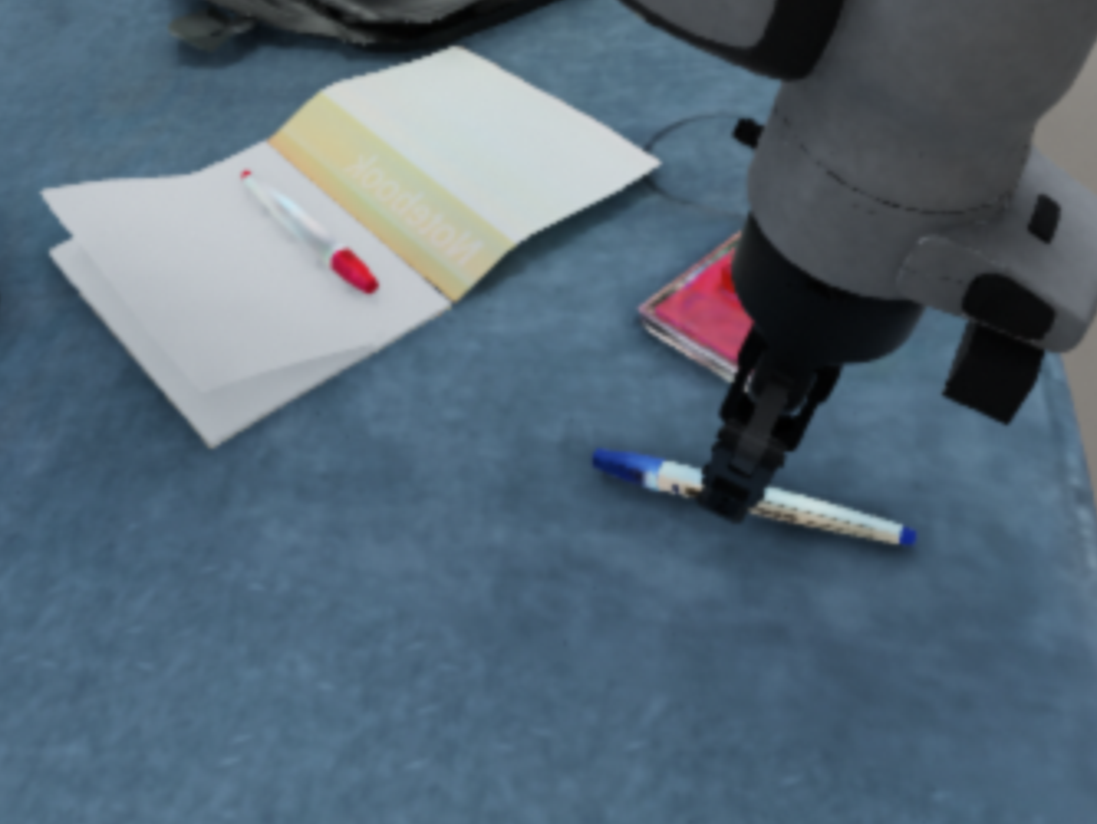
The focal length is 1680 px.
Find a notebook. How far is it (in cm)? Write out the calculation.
Position in the image: (459, 182)
Edges: (111, 329), (527, 85)
Apparent span = √((527 − 111)² + (329 − 85)²) = 482 px
True span ≈ 29.0 cm
Depth = focal length × true span / apparent span = 1680 × 29.0 / 482 = 101.1 cm
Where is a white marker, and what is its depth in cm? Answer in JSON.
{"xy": [871, 525], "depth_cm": 72.4}
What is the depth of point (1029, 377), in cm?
57.7
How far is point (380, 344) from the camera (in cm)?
87.6
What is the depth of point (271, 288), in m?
0.91
